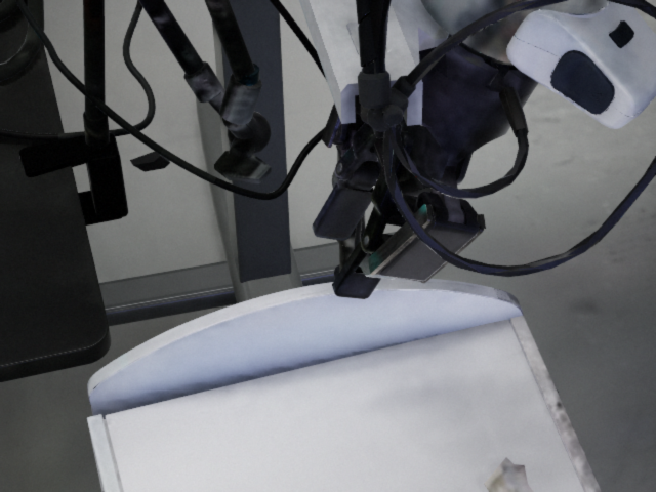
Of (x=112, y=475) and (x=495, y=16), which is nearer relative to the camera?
(x=495, y=16)

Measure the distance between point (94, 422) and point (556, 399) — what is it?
256 mm

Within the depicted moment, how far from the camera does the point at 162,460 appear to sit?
104.8 centimetres

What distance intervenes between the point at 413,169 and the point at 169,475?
0.28 meters

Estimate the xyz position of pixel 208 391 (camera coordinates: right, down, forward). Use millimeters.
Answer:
(-67, 82, 1078)

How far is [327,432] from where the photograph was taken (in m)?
1.06

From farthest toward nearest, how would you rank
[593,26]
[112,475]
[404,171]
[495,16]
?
1. [112,475]
2. [404,171]
3. [593,26]
4. [495,16]

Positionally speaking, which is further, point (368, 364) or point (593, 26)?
point (368, 364)

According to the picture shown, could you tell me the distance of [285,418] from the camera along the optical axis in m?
1.06

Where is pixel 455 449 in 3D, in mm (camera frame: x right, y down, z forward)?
(70, 111, 1047)

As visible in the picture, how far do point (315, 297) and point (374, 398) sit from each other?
6.8 centimetres

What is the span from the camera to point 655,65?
0.92 meters

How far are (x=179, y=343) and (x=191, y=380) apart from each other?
3.4 centimetres

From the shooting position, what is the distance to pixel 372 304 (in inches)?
42.10

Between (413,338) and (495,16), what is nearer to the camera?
(495,16)

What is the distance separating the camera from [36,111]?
1417 millimetres

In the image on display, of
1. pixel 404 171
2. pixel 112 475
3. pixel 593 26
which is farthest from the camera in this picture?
pixel 112 475

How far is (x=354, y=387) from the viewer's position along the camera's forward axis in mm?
1077

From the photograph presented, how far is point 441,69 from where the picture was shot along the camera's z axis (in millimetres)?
924

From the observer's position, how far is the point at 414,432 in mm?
1056

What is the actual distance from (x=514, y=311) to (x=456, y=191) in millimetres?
258

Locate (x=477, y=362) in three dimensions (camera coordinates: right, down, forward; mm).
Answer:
(85, 66, 1087)

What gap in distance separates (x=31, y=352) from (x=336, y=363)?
26.5 cm
